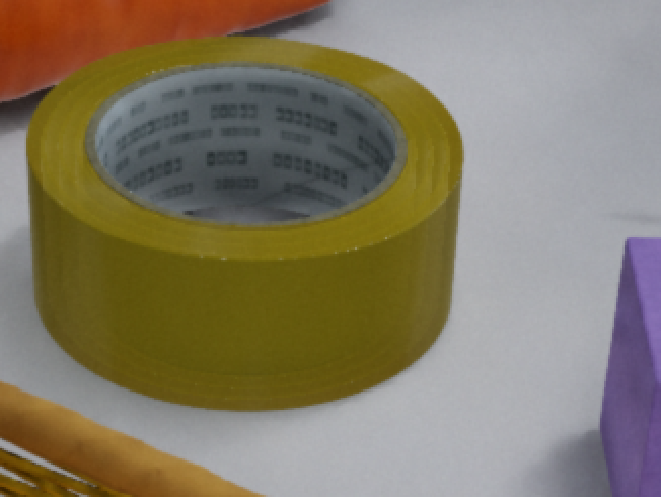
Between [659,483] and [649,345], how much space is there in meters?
0.03

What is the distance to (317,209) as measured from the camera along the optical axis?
624mm

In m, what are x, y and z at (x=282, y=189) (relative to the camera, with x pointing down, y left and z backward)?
(-0.016, 0.013, -0.625)

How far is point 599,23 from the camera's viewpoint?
0.73 m

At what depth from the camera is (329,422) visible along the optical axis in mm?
550

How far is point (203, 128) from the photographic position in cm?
61.3

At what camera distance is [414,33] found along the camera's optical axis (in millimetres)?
722

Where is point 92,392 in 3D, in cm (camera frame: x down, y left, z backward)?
(3.6, 6.0, -55.7)

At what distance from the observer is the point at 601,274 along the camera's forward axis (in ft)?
2.00

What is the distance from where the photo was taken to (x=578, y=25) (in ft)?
2.40

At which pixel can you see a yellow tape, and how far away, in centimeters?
[157, 116], 60.2 centimeters

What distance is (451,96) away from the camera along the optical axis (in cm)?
68.9
